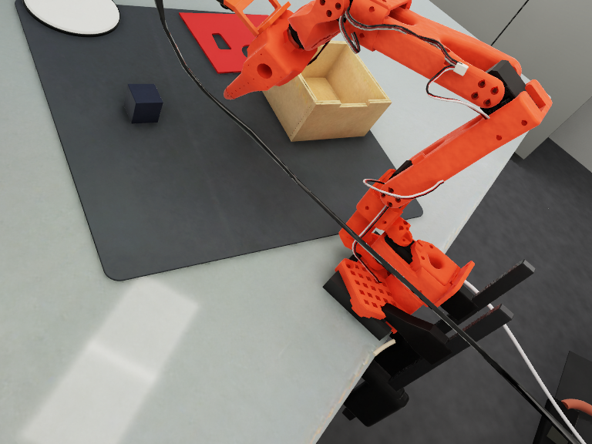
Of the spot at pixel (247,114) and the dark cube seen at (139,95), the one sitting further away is the spot at pixel (247,114).
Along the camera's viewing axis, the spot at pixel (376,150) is 69.0 centimetres out.
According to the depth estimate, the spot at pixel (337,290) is 50.9 centimetres from the camera.
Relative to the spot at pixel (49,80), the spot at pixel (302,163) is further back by 8.3 centimetres.
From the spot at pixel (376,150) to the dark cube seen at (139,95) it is 32.0 centimetres.
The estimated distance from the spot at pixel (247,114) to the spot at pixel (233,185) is 12.2 centimetres.
